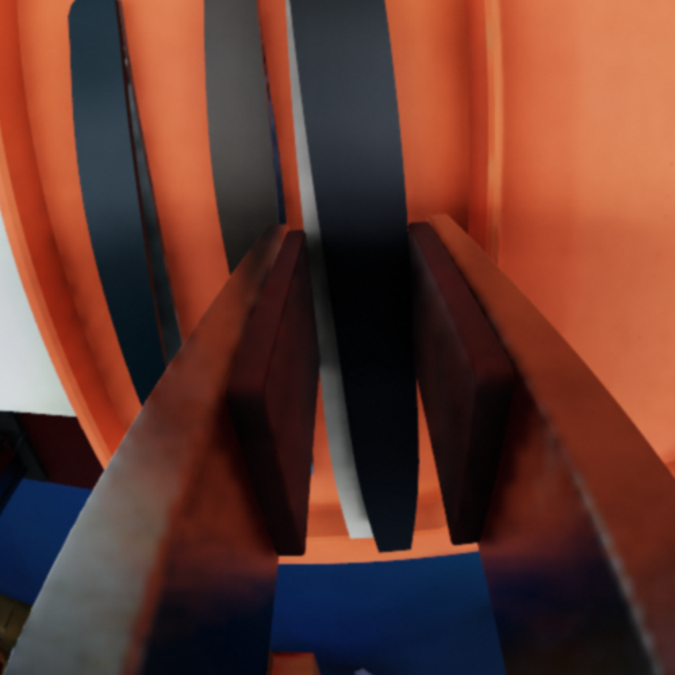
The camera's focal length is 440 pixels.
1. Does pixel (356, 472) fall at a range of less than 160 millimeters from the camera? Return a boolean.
True
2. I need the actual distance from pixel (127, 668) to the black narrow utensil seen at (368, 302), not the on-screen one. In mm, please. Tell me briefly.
approx 61 millimeters
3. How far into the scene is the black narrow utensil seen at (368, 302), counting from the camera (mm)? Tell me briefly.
Maybe 69 millimeters.
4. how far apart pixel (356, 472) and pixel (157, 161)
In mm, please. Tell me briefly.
I'd say 78 millimeters.
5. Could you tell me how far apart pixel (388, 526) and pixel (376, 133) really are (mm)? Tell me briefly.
~84 millimeters
